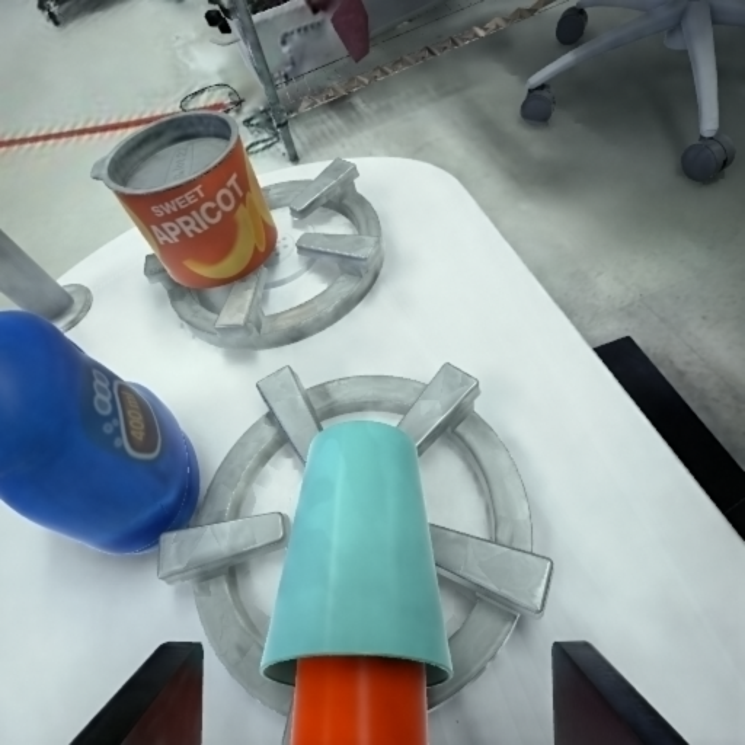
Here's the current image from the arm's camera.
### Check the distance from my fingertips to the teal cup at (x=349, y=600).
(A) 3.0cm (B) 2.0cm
B

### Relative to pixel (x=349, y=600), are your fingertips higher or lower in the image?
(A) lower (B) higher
A

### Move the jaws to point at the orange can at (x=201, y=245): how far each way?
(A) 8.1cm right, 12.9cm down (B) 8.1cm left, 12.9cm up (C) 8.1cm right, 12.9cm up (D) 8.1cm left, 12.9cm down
B

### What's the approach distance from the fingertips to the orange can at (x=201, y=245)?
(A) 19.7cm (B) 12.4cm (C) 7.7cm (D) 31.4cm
B

